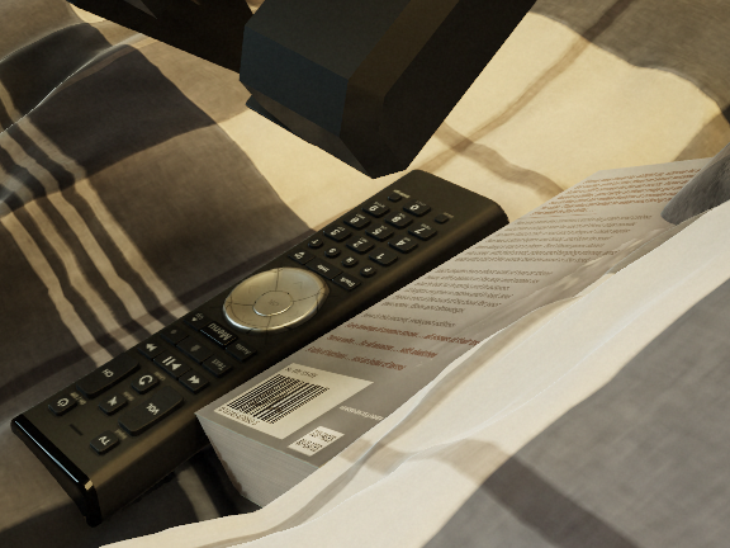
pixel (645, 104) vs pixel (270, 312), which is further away Pixel (645, 104)
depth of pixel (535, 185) 43.8 cm
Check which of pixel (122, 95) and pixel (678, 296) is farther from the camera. Pixel (122, 95)
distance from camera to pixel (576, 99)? 47.2 cm
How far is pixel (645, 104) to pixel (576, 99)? 3.1 cm
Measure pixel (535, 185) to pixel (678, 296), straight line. 26.2 cm
